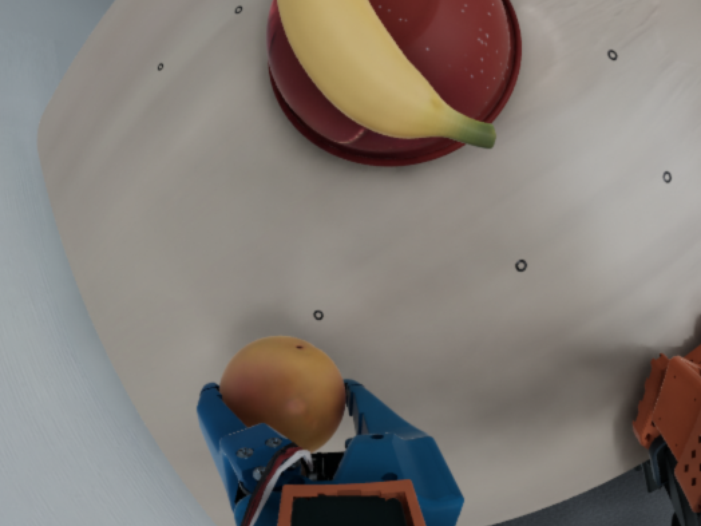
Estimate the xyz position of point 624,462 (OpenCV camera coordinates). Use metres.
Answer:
(0.206, 0.149, 0.184)

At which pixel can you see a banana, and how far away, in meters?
[349,48], 0.112 meters

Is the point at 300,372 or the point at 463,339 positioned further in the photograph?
the point at 463,339

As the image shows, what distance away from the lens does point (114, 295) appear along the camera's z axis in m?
0.307

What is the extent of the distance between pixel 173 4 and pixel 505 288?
34.9cm

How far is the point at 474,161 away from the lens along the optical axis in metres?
0.191

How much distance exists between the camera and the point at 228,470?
10.3 cm

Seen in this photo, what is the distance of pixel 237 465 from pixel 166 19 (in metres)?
0.339

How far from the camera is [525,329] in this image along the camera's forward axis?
7.76 inches

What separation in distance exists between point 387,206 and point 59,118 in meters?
0.409

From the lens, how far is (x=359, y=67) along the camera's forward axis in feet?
0.374

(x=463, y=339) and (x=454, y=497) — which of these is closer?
(x=454, y=497)

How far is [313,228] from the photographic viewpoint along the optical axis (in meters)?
0.228

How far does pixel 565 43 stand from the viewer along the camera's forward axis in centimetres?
15.9

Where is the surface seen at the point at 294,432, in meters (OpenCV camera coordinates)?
(-0.022, 0.072, 0.138)

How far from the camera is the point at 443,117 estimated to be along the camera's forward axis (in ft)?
0.402

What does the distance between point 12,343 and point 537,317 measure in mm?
472
